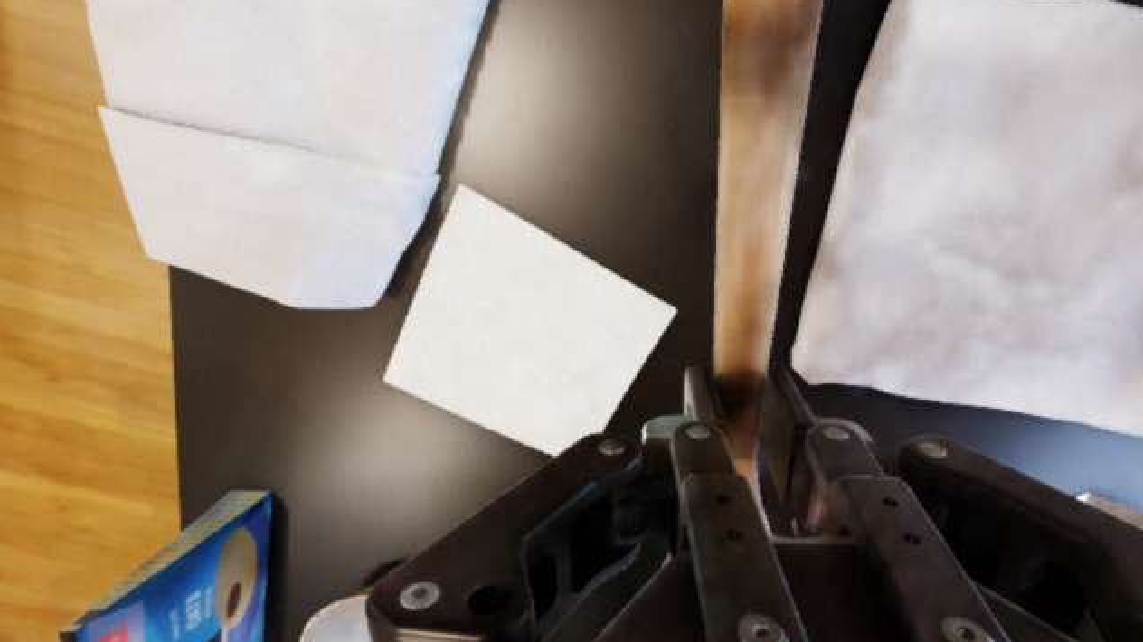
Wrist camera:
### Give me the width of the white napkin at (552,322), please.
0.168 m

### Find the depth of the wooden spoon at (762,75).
0.132 m

